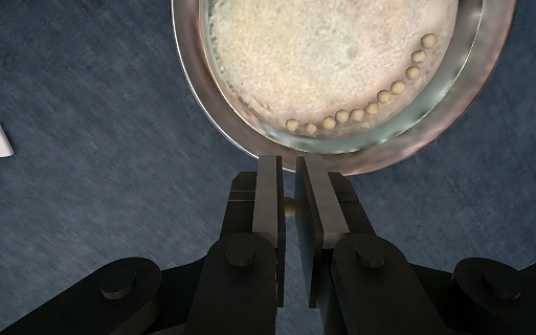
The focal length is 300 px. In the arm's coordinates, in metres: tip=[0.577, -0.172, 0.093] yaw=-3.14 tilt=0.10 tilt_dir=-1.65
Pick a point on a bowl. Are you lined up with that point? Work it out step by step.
Bowl: at (205, 65)
Going straight down, the gripper lands at: (279, 129)
Error right in the image ≈ -0.033 m
Error up in the image ≈ 0.032 m
Image right, in the arm's axes = (cos(yaw), sin(yaw)) = (cos(-3.14), sin(-3.14)) = (-1.000, -0.002)
Image up, in the arm's axes = (-sin(yaw), cos(yaw)) = (0.002, -1.000)
Move = error right × image right + error up × image up = -0.033 × (-1.000, -0.002) + 0.032 × (0.002, -1.000) = (0.033, -0.032) m
Goal = tip + move = (0.577, -0.172) + (0.033, -0.032) = (0.610, -0.204) m
Distance to move = √(0.033² + (-0.032)²) = 0.046 m
Lined up (within 0.02 m)? 0.046 ≥ 0.02, so no
